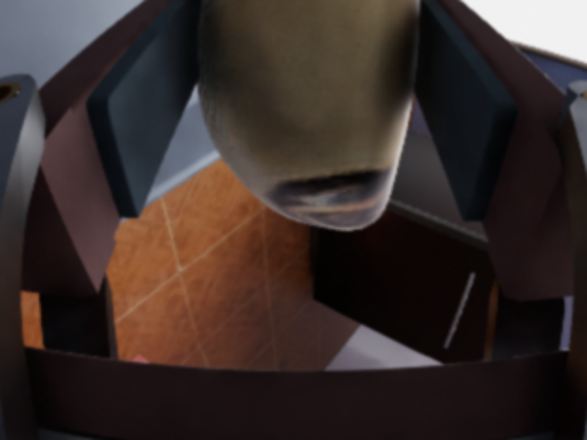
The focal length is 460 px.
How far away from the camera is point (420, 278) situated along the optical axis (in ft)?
6.184

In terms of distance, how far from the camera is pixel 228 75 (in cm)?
8.1

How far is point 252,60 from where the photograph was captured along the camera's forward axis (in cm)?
7.7

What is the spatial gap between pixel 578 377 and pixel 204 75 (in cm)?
8.8

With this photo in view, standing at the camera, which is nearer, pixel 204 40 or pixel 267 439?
pixel 267 439

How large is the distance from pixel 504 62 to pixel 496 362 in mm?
47

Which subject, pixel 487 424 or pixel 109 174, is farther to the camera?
pixel 109 174

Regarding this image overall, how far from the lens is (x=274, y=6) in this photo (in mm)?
74

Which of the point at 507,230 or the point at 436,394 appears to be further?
the point at 507,230

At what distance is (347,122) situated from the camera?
0.244 ft

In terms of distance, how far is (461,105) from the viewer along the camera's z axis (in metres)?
0.061

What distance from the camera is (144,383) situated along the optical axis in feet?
0.079

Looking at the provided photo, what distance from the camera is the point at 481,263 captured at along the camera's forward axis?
1.656 meters

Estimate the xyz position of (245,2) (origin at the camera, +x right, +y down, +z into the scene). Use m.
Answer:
(-0.010, -0.039, 0.076)

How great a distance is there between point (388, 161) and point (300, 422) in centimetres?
6.6

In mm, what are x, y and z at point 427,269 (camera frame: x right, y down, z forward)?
(554, 211, 1835)

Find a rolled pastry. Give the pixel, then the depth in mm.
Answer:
(287,13), 74 mm

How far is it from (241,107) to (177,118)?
0.012 meters
